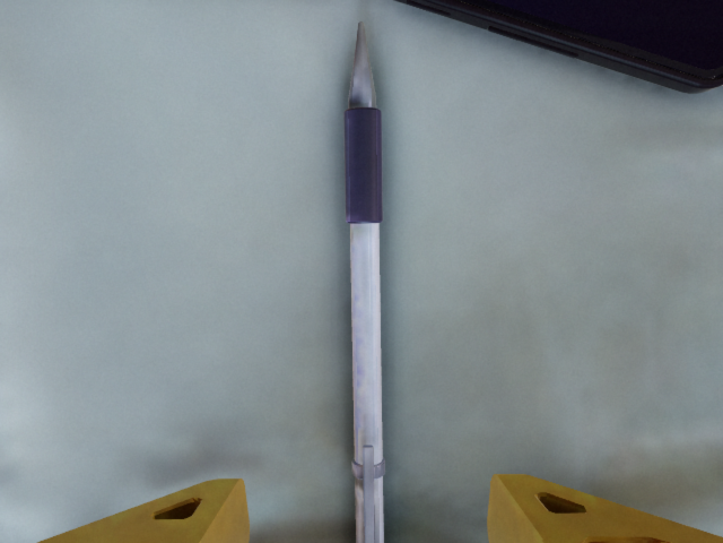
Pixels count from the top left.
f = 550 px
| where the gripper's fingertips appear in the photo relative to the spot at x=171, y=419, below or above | Below. |
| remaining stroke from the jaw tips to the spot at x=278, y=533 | 4.9 centimetres. |
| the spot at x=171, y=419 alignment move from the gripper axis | Left by 5.4 centimetres, down by 3.2 centimetres. |
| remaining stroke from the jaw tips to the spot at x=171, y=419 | 6.0 centimetres. |
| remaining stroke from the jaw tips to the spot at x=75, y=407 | 6.2 centimetres. |
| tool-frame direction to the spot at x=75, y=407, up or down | Down. |
